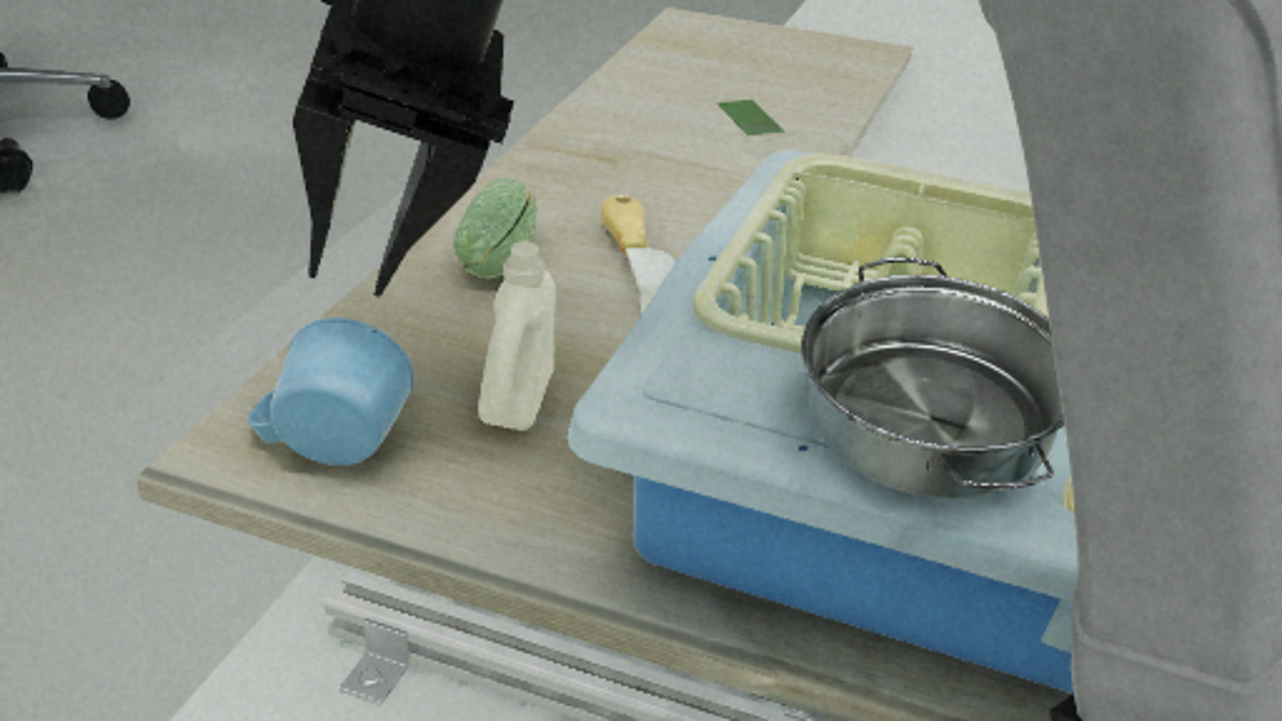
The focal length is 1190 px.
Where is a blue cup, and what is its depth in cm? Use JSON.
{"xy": [336, 361], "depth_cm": 51.7}
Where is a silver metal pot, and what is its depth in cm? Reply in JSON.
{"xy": [947, 369], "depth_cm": 45.9}
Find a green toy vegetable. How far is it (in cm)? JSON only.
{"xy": [504, 209], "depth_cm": 67.4}
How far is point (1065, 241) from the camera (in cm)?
26.1
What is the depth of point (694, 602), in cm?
48.1
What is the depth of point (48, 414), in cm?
177.7
